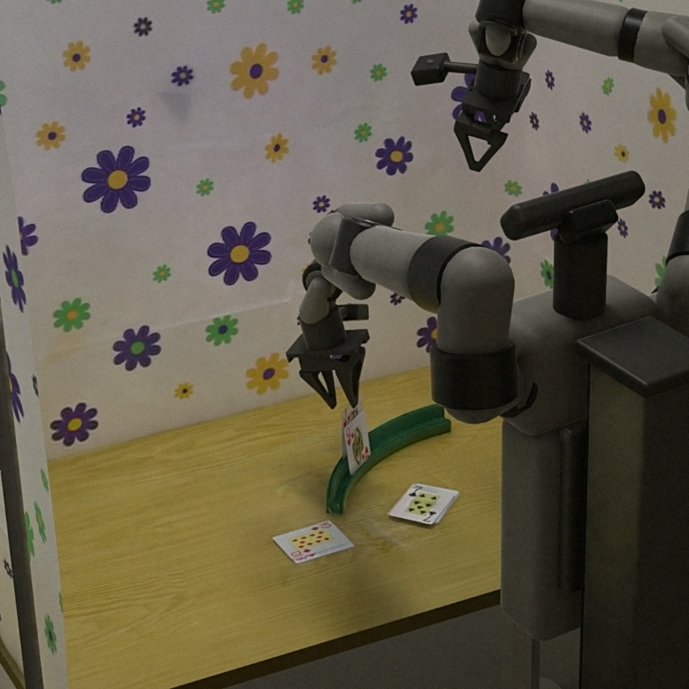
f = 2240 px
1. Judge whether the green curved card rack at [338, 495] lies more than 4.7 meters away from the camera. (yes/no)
No
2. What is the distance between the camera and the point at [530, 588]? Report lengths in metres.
Maybe 2.63 meters.
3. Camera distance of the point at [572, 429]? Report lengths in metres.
Approximately 2.52 meters.
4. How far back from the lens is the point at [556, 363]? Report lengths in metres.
The camera is 2.49 meters from the point at [556, 363].
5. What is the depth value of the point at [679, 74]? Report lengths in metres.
Estimated at 2.64 meters.
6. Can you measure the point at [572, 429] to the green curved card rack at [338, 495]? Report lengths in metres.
Just about 0.63 meters.
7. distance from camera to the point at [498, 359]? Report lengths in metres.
The depth is 2.44 meters.
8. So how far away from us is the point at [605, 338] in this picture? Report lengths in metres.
The camera is 2.47 meters from the point at [605, 338].
